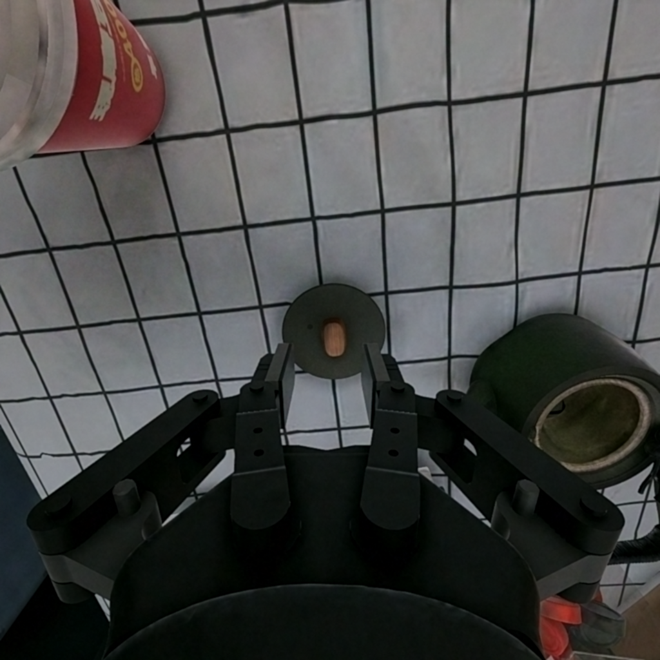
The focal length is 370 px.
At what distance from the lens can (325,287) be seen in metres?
0.202

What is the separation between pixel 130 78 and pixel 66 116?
0.040m

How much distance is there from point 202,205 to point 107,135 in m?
0.057

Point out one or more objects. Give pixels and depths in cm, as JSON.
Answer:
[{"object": "dark green lid", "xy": [329, 350], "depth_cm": 20.8}]

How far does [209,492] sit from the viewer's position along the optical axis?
0.089 m

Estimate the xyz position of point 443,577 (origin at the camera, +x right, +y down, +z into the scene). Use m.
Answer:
(0.022, 0.047, 0.069)

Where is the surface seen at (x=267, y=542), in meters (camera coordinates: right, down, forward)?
(-0.012, 0.041, 0.071)

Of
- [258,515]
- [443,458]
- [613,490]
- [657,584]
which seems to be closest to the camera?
[258,515]

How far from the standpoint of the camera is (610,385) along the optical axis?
0.736 ft

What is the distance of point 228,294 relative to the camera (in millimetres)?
218

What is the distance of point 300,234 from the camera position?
0.205m

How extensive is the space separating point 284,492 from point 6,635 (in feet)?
2.139

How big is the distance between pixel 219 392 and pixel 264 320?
6.1cm

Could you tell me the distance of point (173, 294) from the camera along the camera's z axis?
218 mm

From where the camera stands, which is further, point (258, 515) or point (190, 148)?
point (190, 148)

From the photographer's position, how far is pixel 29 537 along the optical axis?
40.7cm

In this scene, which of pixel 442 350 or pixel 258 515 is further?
pixel 442 350

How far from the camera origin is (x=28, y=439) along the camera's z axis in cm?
25.8
